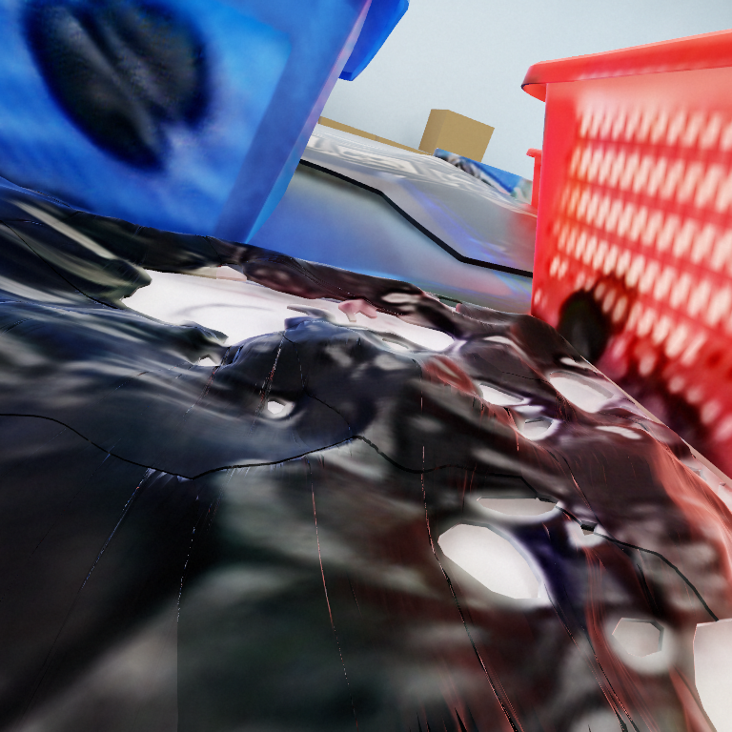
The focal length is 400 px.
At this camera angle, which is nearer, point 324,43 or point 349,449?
point 349,449

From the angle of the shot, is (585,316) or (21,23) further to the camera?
(585,316)

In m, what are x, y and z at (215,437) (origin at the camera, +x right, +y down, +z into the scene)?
(-0.026, 0.012, 0.068)

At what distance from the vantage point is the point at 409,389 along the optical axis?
0.10 meters

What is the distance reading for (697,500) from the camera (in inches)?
4.07

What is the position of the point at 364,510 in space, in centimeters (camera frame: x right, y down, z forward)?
(0.0, 2.4, 6.6)

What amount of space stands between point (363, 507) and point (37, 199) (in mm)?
148

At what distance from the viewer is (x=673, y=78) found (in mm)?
140

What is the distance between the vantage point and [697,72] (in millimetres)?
132

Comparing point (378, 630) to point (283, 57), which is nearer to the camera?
point (378, 630)

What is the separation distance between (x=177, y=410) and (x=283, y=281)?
10.0cm

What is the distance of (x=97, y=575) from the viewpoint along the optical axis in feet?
0.12

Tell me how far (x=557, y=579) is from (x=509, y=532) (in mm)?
11

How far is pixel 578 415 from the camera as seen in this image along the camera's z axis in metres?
0.14

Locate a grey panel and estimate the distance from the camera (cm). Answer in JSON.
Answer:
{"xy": [429, 193], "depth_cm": 51.3}

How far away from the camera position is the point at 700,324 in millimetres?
138

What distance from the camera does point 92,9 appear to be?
0.13 metres

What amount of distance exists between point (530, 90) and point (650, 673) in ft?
0.86
